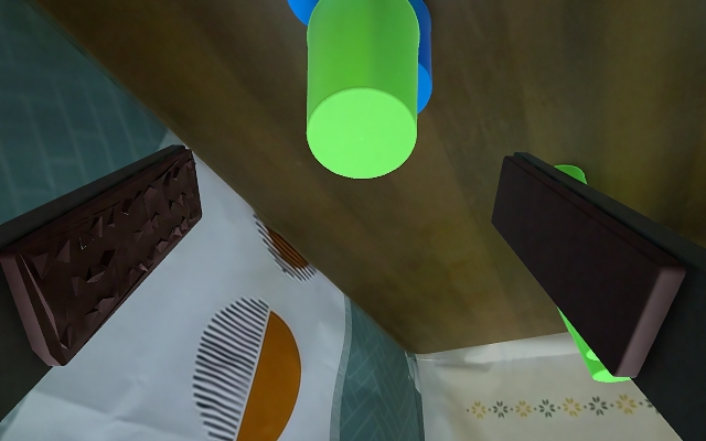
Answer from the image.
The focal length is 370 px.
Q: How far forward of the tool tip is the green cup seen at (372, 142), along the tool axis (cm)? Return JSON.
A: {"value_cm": 4.9}
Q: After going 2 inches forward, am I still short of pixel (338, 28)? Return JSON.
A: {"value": true}
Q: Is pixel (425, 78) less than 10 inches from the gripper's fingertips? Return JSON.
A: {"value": true}
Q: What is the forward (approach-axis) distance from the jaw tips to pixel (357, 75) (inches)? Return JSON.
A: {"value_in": 1.8}
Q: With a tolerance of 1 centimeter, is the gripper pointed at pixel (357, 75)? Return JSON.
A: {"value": false}
